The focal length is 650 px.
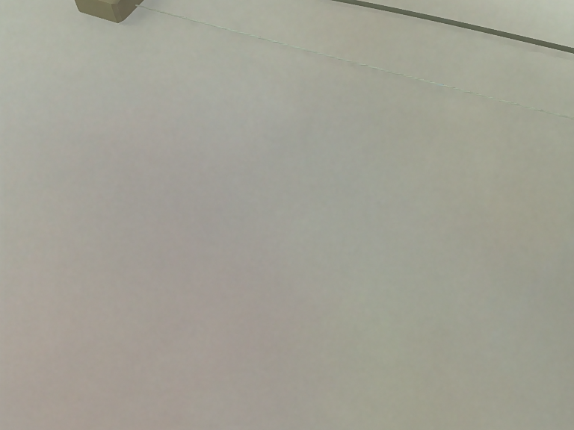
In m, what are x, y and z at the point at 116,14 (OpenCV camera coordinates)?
(-0.208, -0.245, 0.798)

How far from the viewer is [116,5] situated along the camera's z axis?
788mm

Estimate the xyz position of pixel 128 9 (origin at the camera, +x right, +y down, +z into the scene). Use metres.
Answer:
(-0.197, -0.255, 0.809)

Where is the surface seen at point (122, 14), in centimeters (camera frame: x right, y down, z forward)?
(-20.2, -24.7, 80.4)

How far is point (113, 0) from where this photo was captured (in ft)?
2.583

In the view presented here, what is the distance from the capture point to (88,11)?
32.14 inches

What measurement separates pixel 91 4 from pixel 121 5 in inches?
1.56

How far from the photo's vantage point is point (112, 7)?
78.9 centimetres

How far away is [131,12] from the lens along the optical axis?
818mm

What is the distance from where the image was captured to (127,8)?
0.807 m

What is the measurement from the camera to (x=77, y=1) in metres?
0.812

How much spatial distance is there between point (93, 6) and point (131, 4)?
0.045m

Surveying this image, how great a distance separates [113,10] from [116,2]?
0.036 feet

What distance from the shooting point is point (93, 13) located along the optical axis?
0.816 m

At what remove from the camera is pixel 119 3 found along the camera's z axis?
2.593 feet
